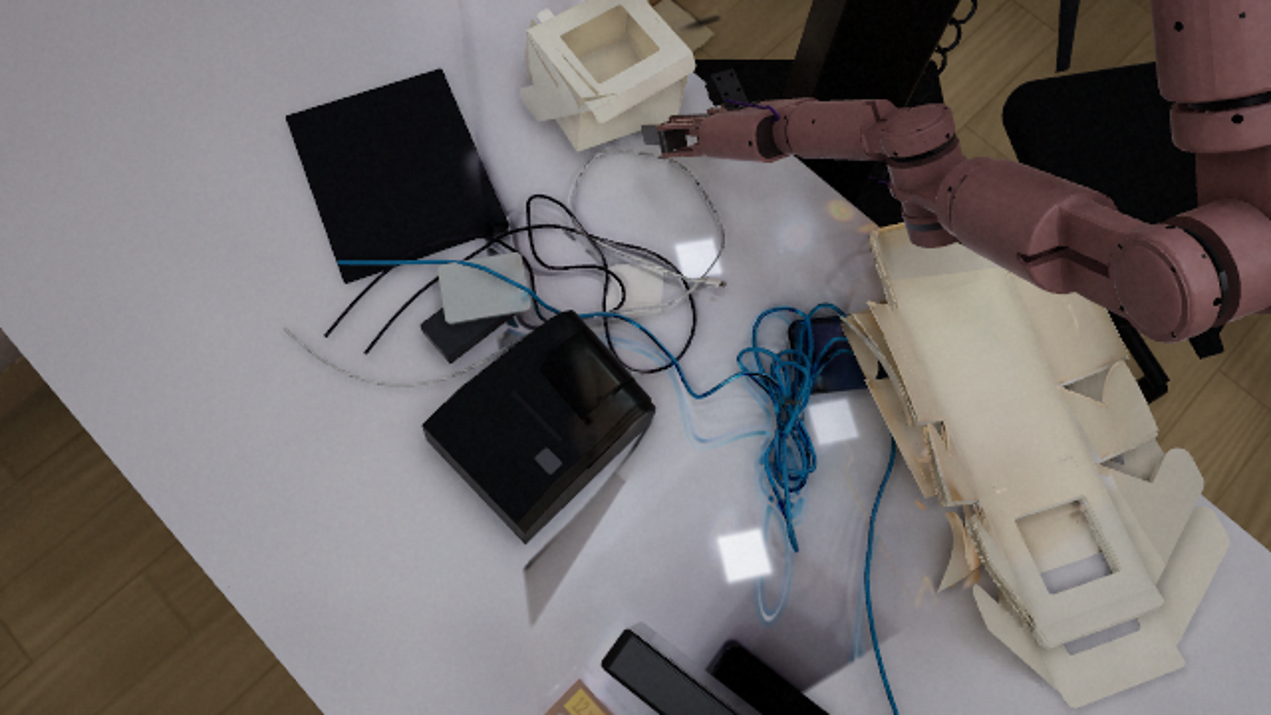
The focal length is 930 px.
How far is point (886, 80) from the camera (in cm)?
125.2
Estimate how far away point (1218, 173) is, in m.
0.514
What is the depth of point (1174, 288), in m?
0.491
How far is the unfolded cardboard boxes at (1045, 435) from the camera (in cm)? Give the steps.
Real span ≈ 36.2 cm
Opposite edges: (952, 274), (1147, 609)
Span in pixels = √((1147 - 952)² + (609 - 274)²) = 388 px
Distance from the camera = focal length × real span / span in pixels = 930 × 36.2 / 388 = 86.8 cm
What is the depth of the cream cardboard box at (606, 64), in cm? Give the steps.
Real span ≈ 18.5 cm
Opposite edges: (520, 94), (680, 39)
Span in pixels = √((680 - 520)² + (94 - 39)²) = 169 px
Distance from the camera = focal length × real span / span in pixels = 930 × 18.5 / 169 = 101.8 cm
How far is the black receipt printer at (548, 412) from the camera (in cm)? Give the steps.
Real span ≈ 17.7 cm
Opposite edges: (470, 487), (611, 353)
Span in pixels = √((611 - 470)² + (487 - 353)²) = 195 px
Distance from the camera = focal length × real span / span in pixels = 930 × 17.7 / 195 = 84.4 cm
